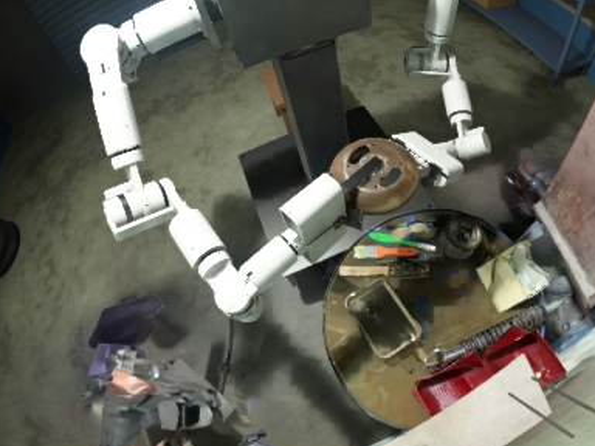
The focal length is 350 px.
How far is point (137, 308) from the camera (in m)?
1.34
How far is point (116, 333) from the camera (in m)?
1.27
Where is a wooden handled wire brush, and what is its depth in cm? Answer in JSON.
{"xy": [409, 270], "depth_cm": 84.0}
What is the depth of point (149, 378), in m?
1.19
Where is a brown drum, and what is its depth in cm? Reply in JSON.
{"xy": [375, 197], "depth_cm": 55.6}
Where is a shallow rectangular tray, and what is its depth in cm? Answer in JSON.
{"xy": [391, 335], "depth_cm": 77.0}
